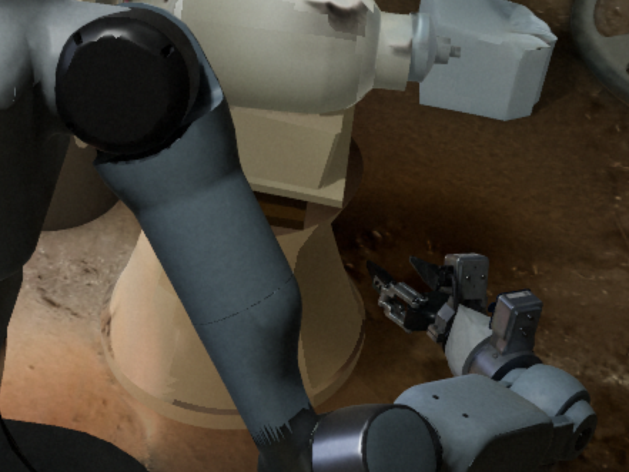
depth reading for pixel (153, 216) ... 117.7 cm
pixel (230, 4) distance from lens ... 156.1 cm
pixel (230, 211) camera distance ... 117.7 cm
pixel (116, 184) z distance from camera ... 117.1 cm
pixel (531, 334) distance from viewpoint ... 157.7 cm
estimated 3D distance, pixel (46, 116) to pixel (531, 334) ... 61.7 cm
